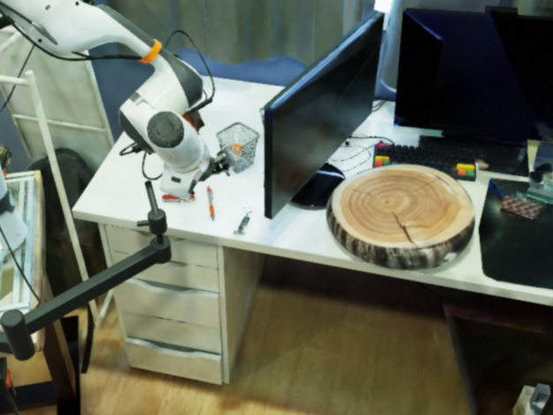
**Question:** What distance separates the black monitor at 308,135 from the camera in m?
**Answer:** 1.66

**Question:** i need the depth for the patterned pouch at 509,209
I need it in m.
**Answer:** 1.85

**Question:** Range to the wood slice at 438,230 in m?
**Answer:** 1.69

**Question:** What's the camera depth reading for the surface at 278,235 in m?
**Answer:** 1.77

